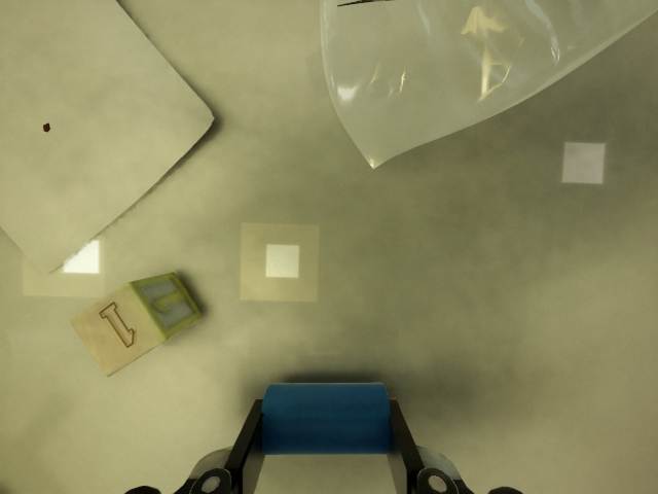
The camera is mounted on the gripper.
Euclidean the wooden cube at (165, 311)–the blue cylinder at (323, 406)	0.084 m
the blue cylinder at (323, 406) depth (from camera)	0.110 m
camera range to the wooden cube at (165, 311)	0.109 m
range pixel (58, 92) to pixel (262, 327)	0.164 m
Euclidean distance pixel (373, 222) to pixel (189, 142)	0.105 m
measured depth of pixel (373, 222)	0.131 m
